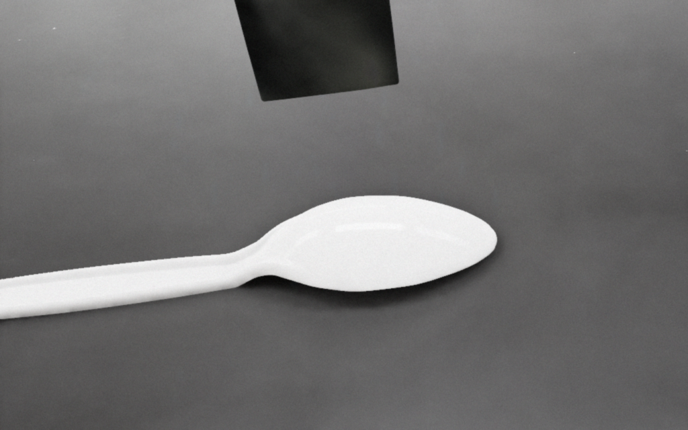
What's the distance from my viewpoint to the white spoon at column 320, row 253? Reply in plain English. Around 15.4 centimeters.
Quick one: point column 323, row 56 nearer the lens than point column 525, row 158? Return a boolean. true
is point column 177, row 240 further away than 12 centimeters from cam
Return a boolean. true
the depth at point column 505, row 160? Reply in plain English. 18.7 centimeters from the camera.
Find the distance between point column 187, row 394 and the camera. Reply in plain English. 14.3 centimeters, roughly.
